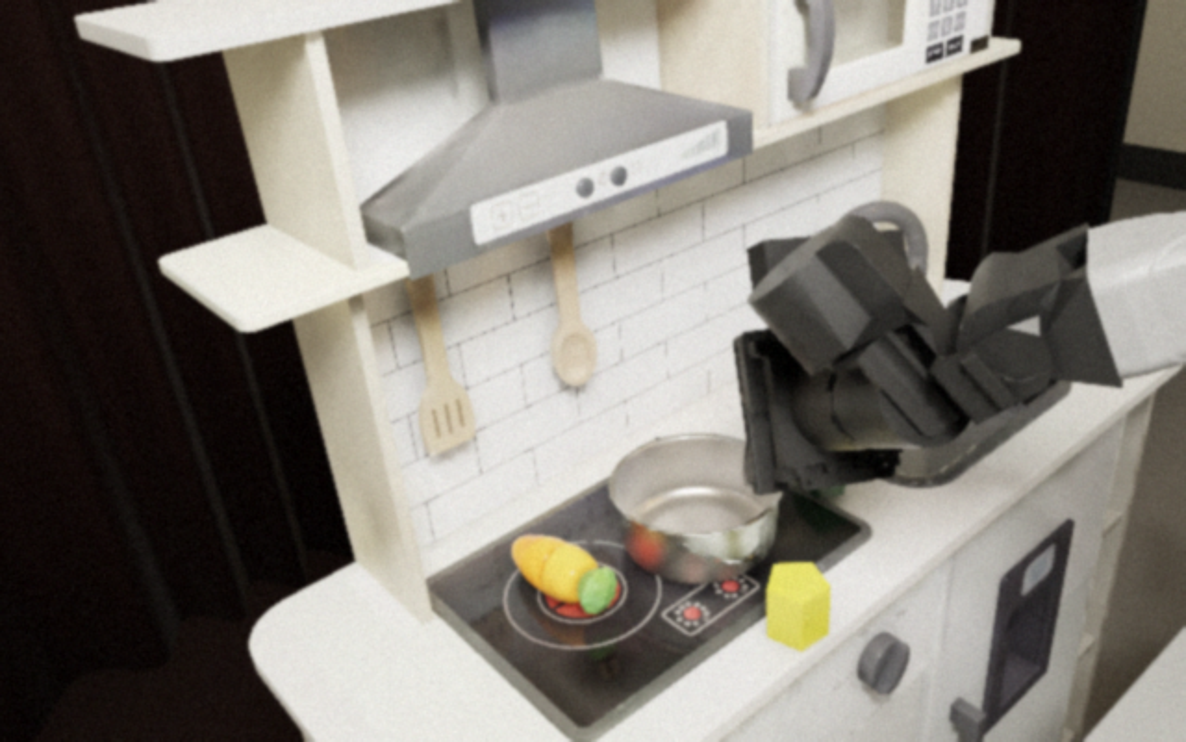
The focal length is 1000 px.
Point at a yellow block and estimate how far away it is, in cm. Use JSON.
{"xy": [803, 618], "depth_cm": 60.9}
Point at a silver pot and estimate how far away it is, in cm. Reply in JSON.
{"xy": [682, 485], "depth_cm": 76.1}
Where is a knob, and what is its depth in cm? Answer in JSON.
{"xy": [890, 657], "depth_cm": 68.6}
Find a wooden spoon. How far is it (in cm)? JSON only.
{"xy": [577, 370], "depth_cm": 76.0}
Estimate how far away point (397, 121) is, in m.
0.623
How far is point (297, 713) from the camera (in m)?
0.614
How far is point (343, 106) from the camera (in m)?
0.597
